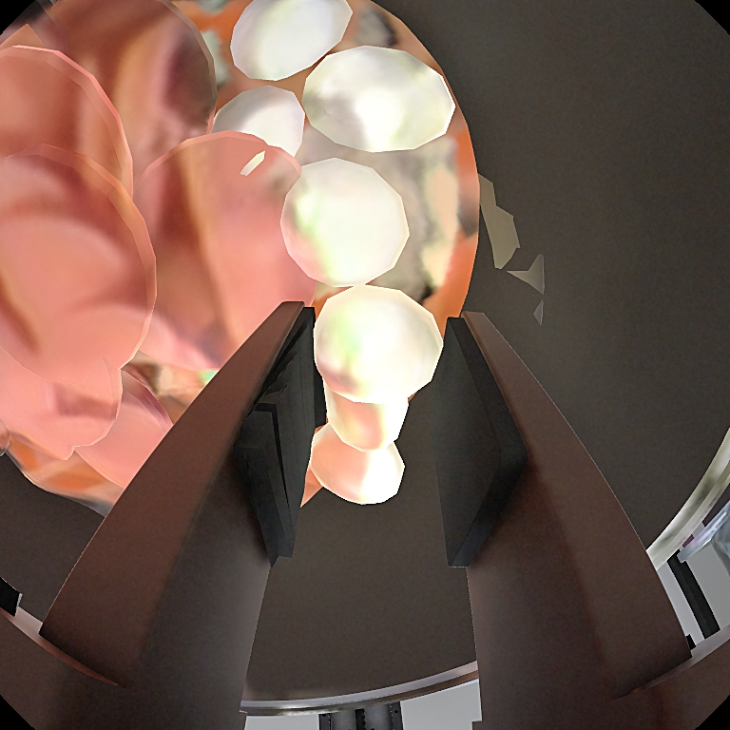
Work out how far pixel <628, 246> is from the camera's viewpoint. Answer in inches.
About 1.6 inches
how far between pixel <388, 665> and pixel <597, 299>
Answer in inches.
About 4.3 inches
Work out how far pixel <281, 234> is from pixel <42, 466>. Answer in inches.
About 3.9 inches
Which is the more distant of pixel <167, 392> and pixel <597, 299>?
Pixel <167, 392>
